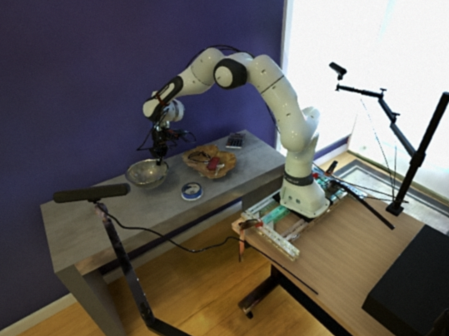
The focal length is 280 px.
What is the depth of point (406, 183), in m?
1.117
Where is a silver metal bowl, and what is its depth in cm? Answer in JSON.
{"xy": [156, 175], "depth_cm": 139.7}
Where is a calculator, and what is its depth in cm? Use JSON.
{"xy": [231, 142], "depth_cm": 169.9}
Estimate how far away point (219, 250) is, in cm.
201.0
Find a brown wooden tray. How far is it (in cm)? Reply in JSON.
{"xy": [230, 165], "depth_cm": 148.2}
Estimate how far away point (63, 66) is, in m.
1.102
